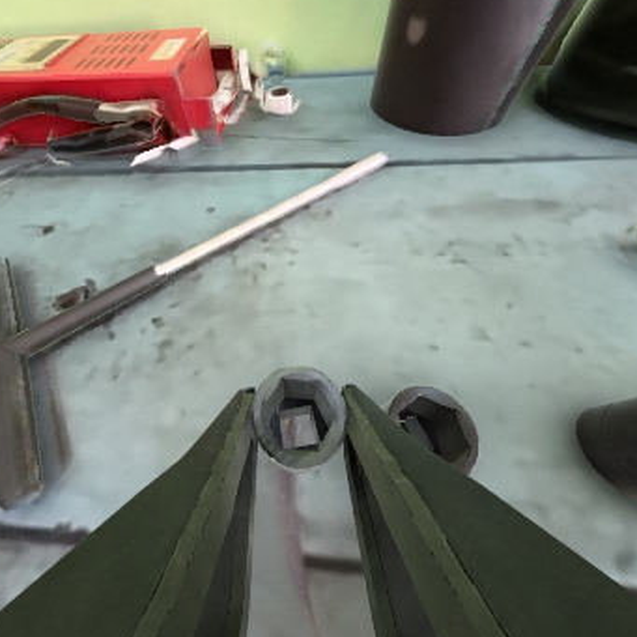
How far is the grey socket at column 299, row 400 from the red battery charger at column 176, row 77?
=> 252 millimeters
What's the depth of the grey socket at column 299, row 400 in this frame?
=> 102 millimeters
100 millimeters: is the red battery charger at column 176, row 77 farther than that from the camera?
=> yes
